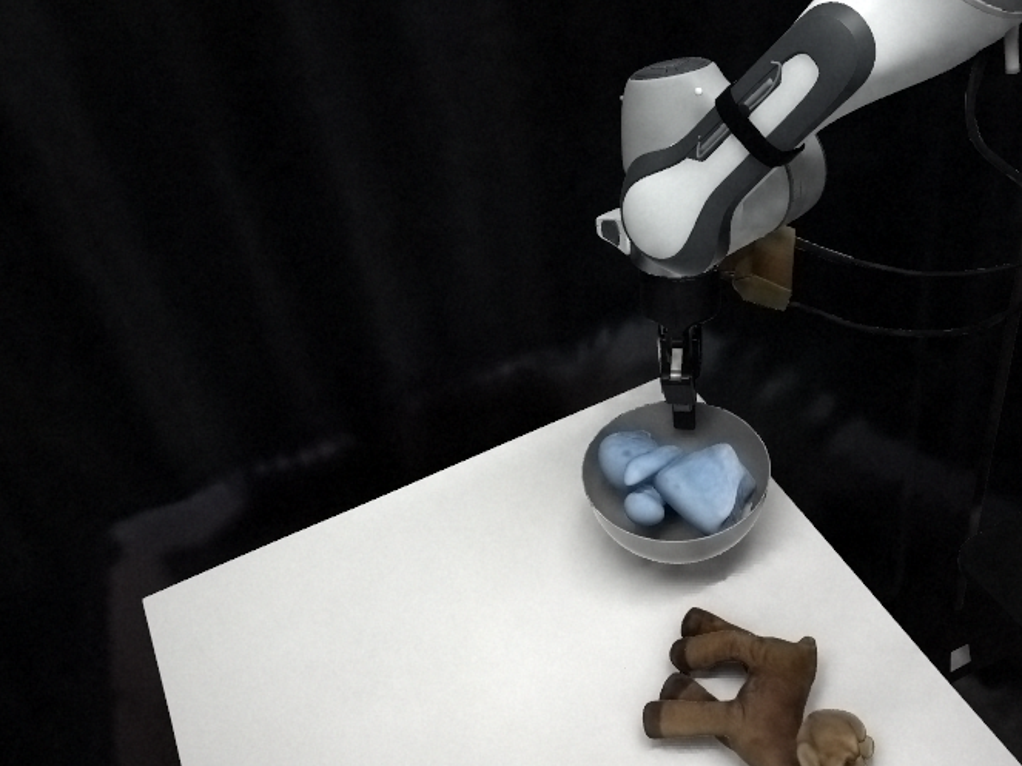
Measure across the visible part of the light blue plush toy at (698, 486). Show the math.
True span ≈ 13.7 cm
Opposite edges: (601, 471), (752, 495)
Apparent span = sqrt((752 - 601)^2 + (495 - 471)^2) = 153 px
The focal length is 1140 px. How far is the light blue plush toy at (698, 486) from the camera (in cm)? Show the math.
Distance = focal length * true span / apparent span = 1140 * 13.7 / 153 = 102.1 cm
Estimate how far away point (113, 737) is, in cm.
151.2
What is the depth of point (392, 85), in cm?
116.6
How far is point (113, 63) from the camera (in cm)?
105.0
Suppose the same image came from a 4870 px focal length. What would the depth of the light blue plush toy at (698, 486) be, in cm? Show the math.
Distance = focal length * true span / apparent span = 4870 * 13.7 / 153 = 436.1 cm
